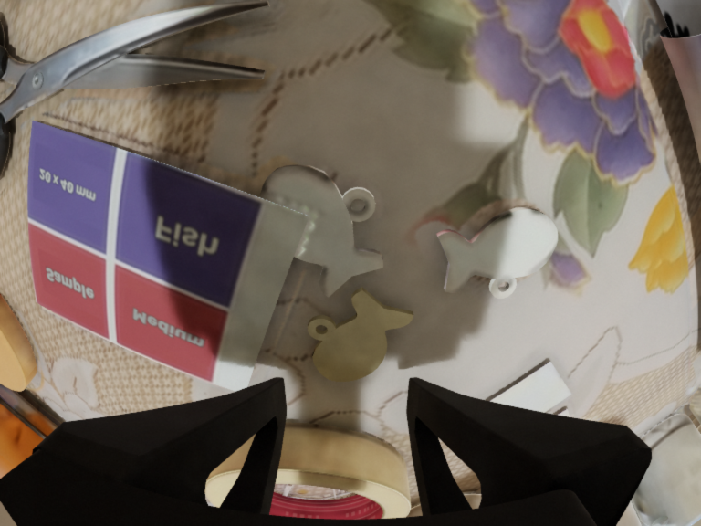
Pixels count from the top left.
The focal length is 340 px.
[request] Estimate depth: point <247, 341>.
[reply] 11.2 cm
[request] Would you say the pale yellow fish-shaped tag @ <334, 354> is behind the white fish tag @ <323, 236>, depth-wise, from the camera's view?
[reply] yes
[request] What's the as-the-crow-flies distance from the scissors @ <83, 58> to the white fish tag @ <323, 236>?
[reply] 9.2 cm
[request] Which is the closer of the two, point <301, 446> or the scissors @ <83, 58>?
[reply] the scissors @ <83, 58>
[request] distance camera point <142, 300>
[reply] 10.5 cm
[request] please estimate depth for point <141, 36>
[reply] 6.1 cm
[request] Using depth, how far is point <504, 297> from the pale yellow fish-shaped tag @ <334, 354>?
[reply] 6.1 cm
